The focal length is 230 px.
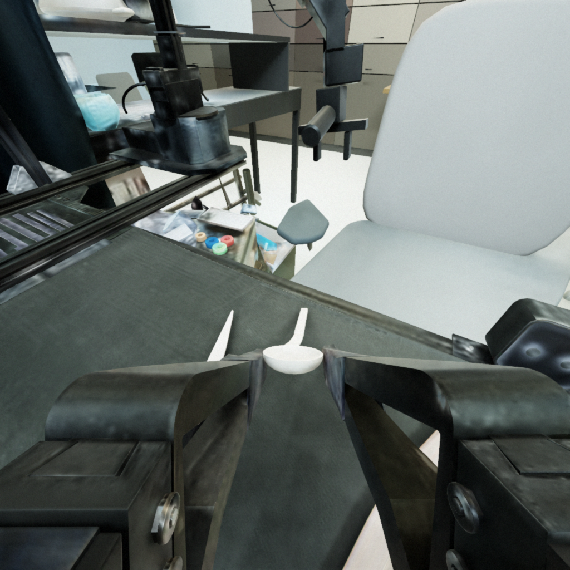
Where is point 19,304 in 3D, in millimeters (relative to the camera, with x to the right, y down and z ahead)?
(-237, 17, 209)

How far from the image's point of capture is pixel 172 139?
373mm

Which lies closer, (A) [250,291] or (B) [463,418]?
(B) [463,418]

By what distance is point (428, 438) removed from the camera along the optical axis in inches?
5.08

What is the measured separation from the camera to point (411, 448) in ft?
0.22

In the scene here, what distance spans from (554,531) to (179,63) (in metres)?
0.50

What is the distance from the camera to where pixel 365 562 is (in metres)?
0.10

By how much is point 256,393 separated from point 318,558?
0.277 feet

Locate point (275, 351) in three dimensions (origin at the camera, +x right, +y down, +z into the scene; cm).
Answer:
(-0.5, 3.4, 11.9)

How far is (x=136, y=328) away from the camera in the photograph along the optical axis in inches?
7.57

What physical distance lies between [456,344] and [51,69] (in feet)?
2.22

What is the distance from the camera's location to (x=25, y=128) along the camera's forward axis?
34.1cm

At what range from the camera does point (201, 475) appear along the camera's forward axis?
2.43 inches

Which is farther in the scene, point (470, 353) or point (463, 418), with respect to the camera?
point (470, 353)

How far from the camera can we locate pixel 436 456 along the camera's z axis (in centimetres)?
12.3

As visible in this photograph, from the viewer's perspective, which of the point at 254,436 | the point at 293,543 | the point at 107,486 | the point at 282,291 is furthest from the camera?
the point at 282,291

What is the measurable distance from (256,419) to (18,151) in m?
0.46
